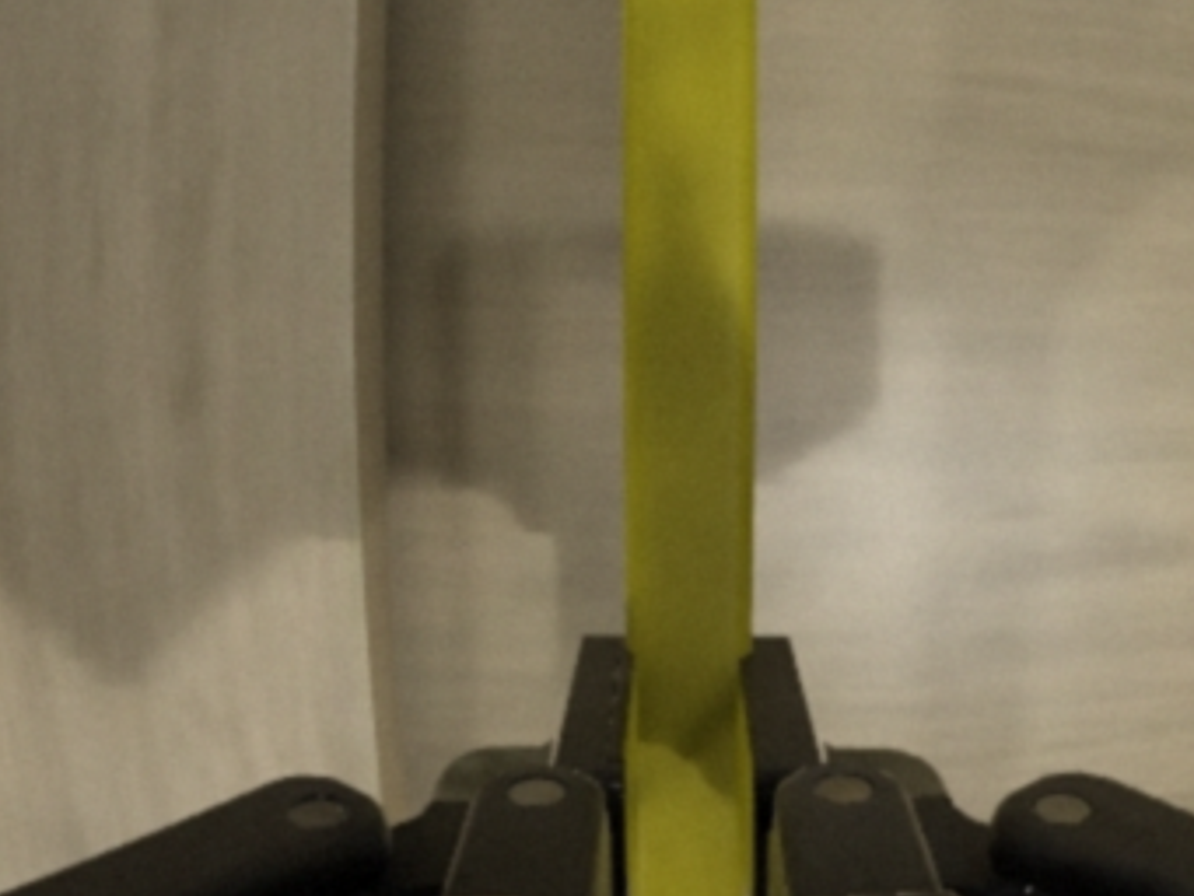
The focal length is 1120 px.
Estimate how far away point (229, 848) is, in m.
0.08
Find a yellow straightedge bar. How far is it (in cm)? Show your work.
Pixel: (663, 131)
Edge pixels: (623, 472), (755, 472)
Apparent span = 755 - 623 = 132 px
Physical span ≈ 1.5 cm
Depth = focal length * physical span / apparent span = 1120 * 1.5 / 132 = 12.7 cm
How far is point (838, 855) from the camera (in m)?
0.08
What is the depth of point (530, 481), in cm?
19.2
